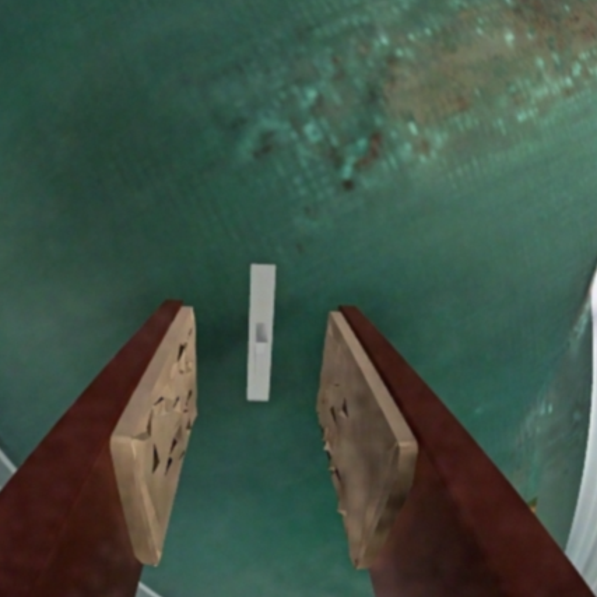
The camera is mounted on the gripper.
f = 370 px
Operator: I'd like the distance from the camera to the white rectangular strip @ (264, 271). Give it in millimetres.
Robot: 78 mm.
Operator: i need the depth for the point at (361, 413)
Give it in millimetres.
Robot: 44 mm.
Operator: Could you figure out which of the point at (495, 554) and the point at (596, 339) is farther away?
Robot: The point at (596, 339).
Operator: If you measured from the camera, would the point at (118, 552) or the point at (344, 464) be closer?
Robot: The point at (118, 552).
